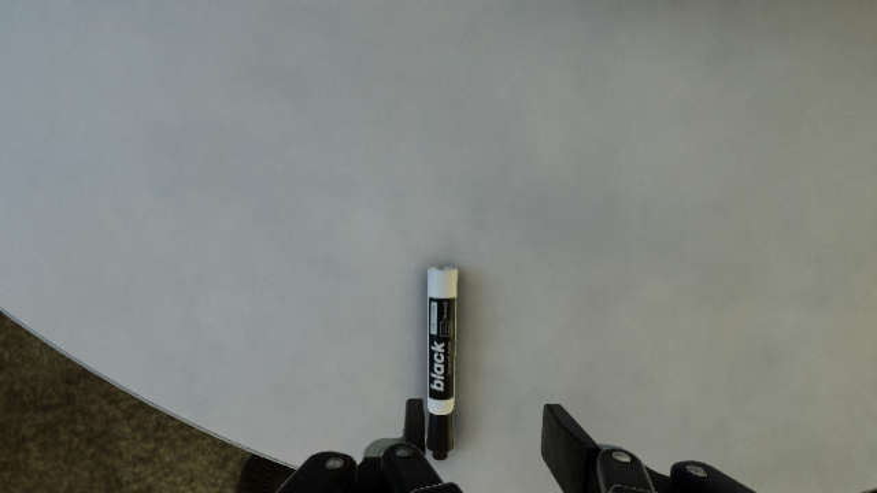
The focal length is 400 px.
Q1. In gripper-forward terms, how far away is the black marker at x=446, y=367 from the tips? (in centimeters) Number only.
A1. 8.8

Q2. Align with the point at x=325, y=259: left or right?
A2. left

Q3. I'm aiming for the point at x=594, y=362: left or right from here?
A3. right

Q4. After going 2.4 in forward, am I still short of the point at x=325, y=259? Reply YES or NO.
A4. YES

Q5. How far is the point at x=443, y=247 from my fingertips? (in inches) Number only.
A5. 4.9

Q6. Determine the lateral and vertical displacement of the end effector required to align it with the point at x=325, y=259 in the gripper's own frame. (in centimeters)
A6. left 8.3, up 5.9

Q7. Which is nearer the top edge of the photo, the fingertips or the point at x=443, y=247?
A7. the point at x=443, y=247

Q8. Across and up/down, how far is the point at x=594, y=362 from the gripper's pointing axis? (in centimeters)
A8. right 9.8, down 1.3

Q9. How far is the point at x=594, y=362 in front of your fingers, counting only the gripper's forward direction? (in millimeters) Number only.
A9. 108

